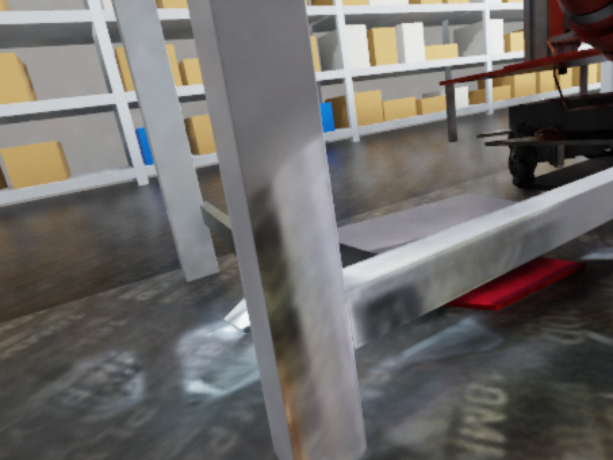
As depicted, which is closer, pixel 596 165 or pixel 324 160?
pixel 324 160

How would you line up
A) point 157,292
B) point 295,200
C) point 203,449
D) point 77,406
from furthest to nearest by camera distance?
point 157,292
point 77,406
point 203,449
point 295,200

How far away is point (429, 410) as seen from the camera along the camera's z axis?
0.300m

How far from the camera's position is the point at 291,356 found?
232mm

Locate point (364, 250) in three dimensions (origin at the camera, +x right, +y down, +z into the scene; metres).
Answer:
(0.069, 0.024, 0.459)

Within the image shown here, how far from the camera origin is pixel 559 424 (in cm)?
26.7

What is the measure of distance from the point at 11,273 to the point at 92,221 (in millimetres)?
520

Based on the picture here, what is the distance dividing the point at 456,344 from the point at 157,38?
1.835 feet

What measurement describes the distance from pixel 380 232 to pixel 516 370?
235 mm

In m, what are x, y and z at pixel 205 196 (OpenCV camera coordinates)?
(-0.389, -0.131, 1.527)

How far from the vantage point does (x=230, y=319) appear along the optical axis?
490 millimetres

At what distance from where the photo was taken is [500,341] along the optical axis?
1.193 feet

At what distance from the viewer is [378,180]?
4.193ft

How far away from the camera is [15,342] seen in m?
0.540

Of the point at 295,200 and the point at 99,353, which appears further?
the point at 99,353

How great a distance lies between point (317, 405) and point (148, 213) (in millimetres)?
1274

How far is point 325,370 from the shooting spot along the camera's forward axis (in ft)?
0.805

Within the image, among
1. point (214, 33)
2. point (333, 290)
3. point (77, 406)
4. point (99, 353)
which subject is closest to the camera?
point (214, 33)

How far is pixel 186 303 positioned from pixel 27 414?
217mm

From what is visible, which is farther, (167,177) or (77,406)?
(167,177)

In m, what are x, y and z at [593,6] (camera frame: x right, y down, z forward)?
(0.249, -0.195, 0.326)

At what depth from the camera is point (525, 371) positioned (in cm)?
32.1

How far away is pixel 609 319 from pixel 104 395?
0.491 meters
